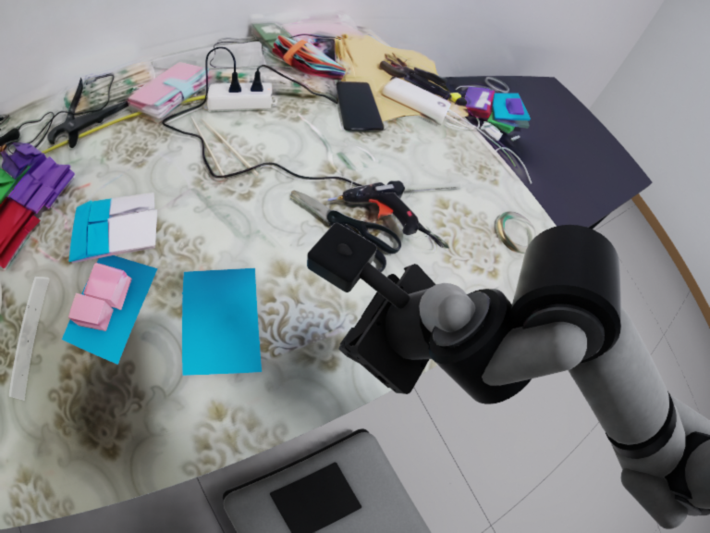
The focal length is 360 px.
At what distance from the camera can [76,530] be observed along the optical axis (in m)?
0.713

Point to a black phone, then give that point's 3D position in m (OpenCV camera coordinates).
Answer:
[353, 95], at (-0.003, -0.370, 0.726)

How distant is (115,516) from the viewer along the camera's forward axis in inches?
30.97

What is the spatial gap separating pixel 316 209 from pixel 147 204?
0.894 ft

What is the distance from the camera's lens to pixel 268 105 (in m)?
0.663

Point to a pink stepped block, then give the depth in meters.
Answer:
(87, 313), 0.383 meters

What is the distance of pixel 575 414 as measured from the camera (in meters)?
1.273

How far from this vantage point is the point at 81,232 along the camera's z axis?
447 mm

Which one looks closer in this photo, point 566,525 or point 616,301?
point 616,301

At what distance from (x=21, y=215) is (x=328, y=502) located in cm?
94.1

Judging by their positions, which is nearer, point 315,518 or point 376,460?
point 315,518

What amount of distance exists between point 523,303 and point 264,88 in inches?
26.23

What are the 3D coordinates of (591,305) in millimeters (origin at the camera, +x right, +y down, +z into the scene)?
(113, 19, 147)

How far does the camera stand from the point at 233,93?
0.627 metres

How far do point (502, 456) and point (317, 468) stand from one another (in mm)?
732

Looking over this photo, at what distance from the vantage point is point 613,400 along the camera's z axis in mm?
179

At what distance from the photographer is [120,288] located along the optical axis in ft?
1.387

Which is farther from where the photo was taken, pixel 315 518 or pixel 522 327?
pixel 315 518

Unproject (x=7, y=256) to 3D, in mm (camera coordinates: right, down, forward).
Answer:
(-574, -16, 401)

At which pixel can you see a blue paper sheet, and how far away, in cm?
(205, 328), 44.4 cm
